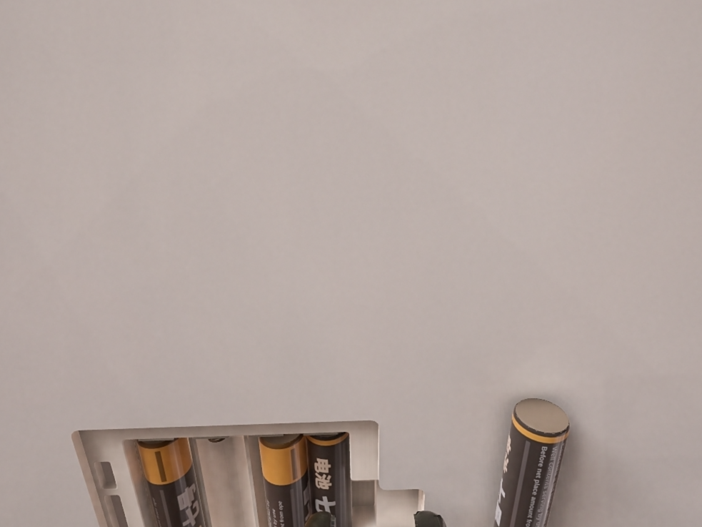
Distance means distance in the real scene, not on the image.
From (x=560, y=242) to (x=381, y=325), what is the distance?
0.034 meters

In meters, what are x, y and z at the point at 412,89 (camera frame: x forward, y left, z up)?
(0.068, -0.009, 0.026)

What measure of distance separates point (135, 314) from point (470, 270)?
2.33 inches

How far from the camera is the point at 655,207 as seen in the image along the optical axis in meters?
0.076

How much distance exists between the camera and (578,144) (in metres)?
0.072

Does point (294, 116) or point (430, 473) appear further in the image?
point (430, 473)

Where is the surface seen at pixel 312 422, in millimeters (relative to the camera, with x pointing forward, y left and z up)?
(95, 8, -33)

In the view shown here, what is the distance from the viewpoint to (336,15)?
0.211ft

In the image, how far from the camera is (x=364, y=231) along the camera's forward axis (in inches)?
3.02

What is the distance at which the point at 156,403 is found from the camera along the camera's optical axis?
8.9 centimetres

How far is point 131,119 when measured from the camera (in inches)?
2.73

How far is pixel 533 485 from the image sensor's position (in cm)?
8.6

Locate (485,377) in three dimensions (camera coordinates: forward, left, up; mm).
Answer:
(88, -26, -22)

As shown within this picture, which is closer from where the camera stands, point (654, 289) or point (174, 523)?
point (654, 289)

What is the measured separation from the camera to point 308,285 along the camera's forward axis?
0.080 meters

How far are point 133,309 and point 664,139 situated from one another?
0.092 metres

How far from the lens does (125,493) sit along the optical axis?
102 millimetres

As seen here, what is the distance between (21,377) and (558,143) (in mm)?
102

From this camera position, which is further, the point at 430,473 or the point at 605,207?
the point at 430,473

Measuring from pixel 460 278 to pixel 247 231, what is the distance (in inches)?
1.47
